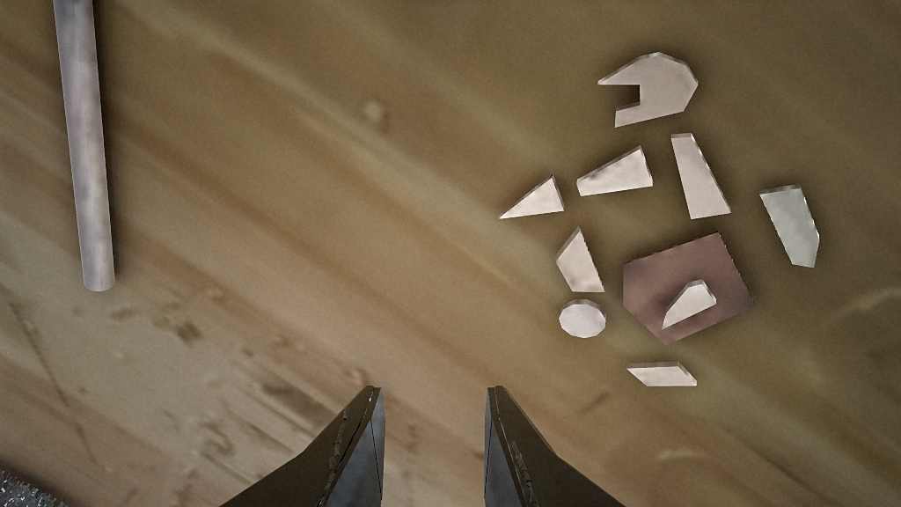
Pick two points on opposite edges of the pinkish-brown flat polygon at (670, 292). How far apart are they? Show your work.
Real size: about 2.4 cm
Edge pixels: (629, 311), (735, 265)
Size in pixels = sqrt((735 - 629)^2 + (311 - 265)^2) = 116 px
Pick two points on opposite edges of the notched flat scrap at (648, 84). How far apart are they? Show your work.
Real size: about 1.2 cm
Edge pixels: (641, 56), (656, 117)
Size in pixels = sqrt((656 - 641)^2 + (117 - 56)^2) = 63 px
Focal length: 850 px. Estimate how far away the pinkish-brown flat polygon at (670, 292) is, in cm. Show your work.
Depth = focal length * real size / size in pixels = 850 * 2.4 / 116 = 17.6 cm
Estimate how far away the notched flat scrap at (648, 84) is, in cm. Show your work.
Depth = focal length * real size / size in pixels = 850 * 1.2 / 63 = 16.2 cm
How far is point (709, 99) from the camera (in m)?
0.15
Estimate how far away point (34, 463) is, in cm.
26.7
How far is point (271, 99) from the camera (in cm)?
17.2
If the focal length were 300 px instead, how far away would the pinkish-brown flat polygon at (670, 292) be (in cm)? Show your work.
Depth = focal length * real size / size in pixels = 300 * 2.4 / 116 = 6.2 cm
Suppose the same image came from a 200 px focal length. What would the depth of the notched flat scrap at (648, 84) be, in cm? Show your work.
Depth = focal length * real size / size in pixels = 200 * 1.2 / 63 = 3.8 cm
